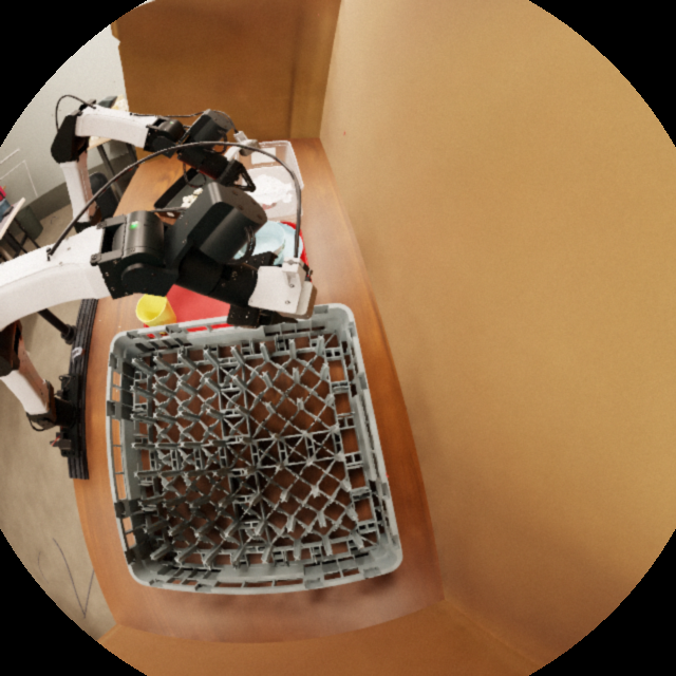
- how much further back is the grey dishwasher rack at (337, 318) compared to pixel (402, 204)
Use a full sentence.
- Behind pixel (402, 204), at a greater camera distance, sits the grey dishwasher rack at (337, 318), by 3.9 inches.
- In this photo, does pixel (254, 85) lie less than 10 inches from the point the shot was taken from? Return a boolean.
- false
- Camera-to-pixel (351, 210) range? Tell me briefly.
- Measured from the camera, pixel (351, 210) is 27.8 inches away.
- What distance is pixel (549, 276) from the camera at? Tell me briefly.
- From the lens, pixel (549, 276) is about 7.3 inches away.
- Say how far pixel (549, 276) is from pixel (213, 346). Tell me briefly.
- distance from pixel (549, 276) to pixel (213, 346) is roughly 22.5 inches
- Figure out whether pixel (213, 346) or pixel (70, 320) is nearer the camera. Use a full sentence.
- Of pixel (70, 320) and pixel (213, 346), the lower depth value goes to pixel (213, 346).
